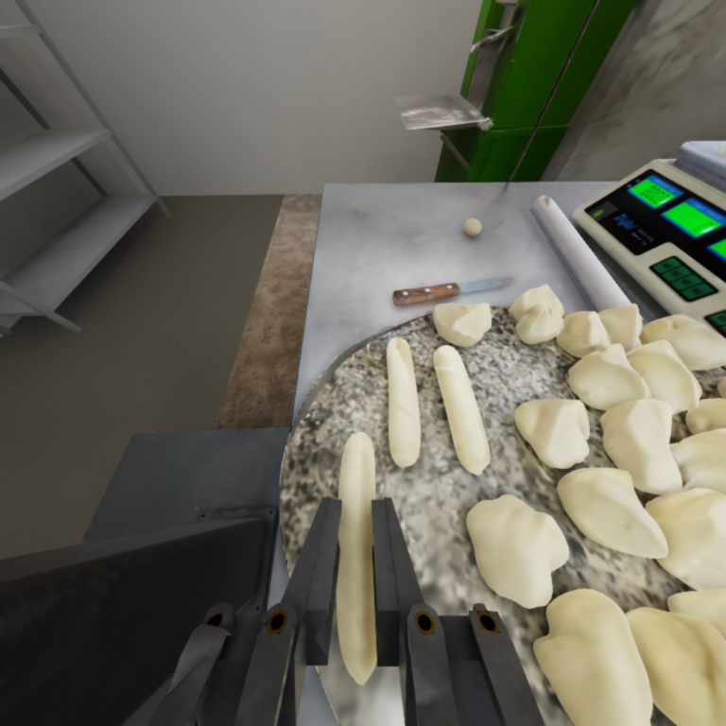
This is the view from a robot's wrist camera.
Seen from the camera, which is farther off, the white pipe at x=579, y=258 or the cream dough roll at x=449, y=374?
The white pipe

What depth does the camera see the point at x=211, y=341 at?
Around 51.6 inches

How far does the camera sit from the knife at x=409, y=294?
Around 11.5 inches

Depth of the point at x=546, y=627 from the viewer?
Around 5.3 inches

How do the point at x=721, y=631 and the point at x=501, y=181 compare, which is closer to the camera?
The point at x=721, y=631

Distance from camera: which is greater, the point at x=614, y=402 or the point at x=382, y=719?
The point at x=614, y=402

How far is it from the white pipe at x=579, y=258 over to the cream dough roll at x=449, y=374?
Around 12.3 inches

